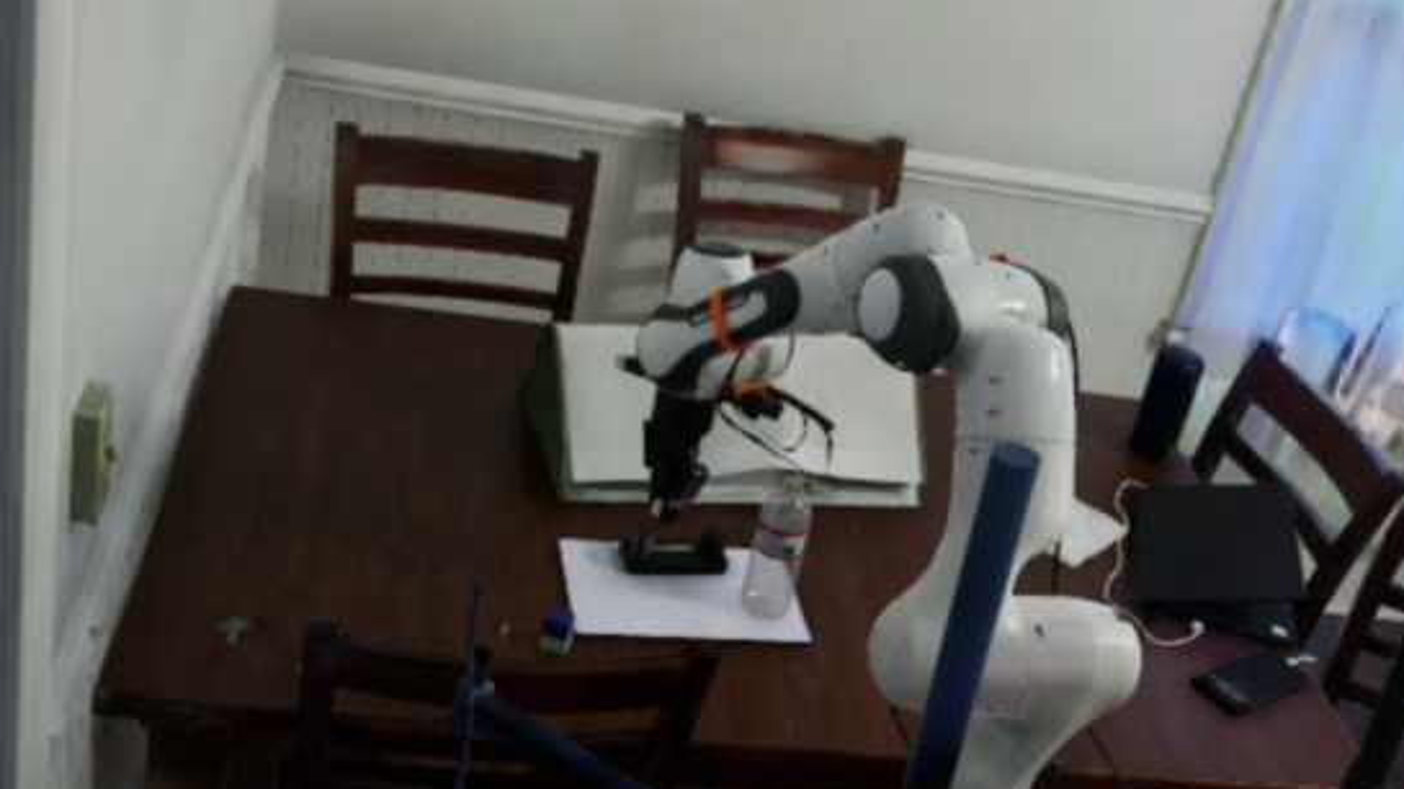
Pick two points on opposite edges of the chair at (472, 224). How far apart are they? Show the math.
True span ≈ 41.8 cm
Endpoints: (329, 208), (587, 238)
Span in the image = √((587 − 329)² + (238 − 208)²) = 260 px
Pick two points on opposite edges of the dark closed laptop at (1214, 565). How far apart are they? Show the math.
True span ≈ 22.3 cm
Endpoints: (1138, 567), (1300, 564)
Span in the image = √((1300 − 1138)² + (567 − 564)²) = 162 px
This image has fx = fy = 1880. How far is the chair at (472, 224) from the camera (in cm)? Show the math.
Distance from the camera = focal length × true span ÷ span in the image = 1880 × 41.8 ÷ 260 = 302.2 cm
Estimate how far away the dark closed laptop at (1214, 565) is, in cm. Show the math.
Distance from the camera = focal length × true span ÷ span in the image = 1880 × 22.3 ÷ 162 = 258.8 cm
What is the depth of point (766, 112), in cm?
349.0
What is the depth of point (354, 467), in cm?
249.5
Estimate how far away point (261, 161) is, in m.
3.314
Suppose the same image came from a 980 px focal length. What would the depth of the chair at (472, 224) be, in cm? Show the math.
Distance from the camera = focal length × true span ÷ span in the image = 980 × 41.8 ÷ 260 = 157.6 cm
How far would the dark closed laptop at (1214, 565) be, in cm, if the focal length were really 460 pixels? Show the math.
Distance from the camera = focal length × true span ÷ span in the image = 460 × 22.3 ÷ 162 = 63.3 cm
